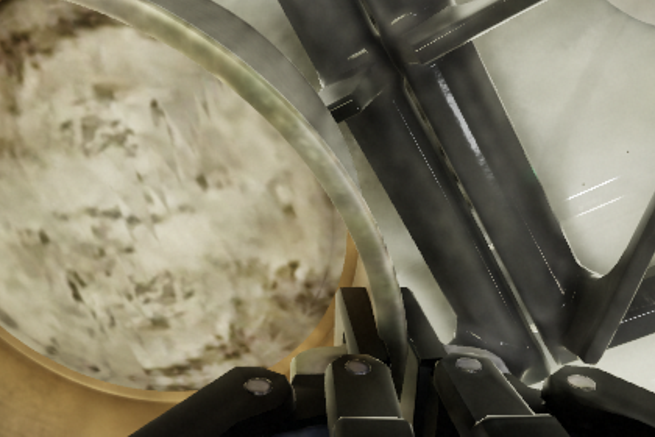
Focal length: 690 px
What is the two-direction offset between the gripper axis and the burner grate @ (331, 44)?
Left by 0.5 cm, up by 6.4 cm
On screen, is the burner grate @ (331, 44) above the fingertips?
Yes
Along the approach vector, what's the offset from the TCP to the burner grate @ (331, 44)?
About 5.8 cm
